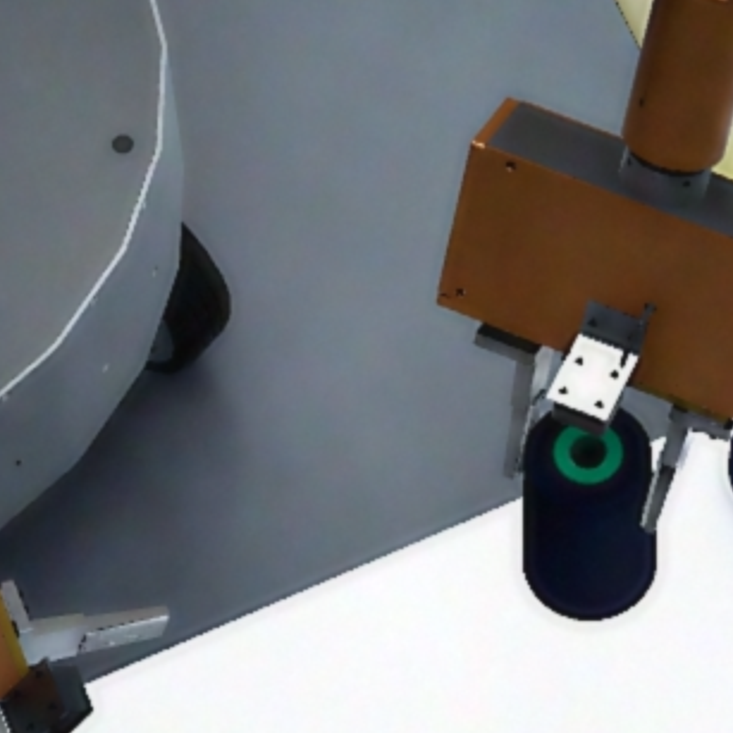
**the depth at the spot at x=672, y=142, in metres? Round it. Number only.**
2.2

**What distance is the spot at x=99, y=285 from the camera at, in metres? Round it. Number only.**
3.1

**What distance separates the spot at x=629, y=450 from the camera, in metres? Round it. Number only.**
2.3

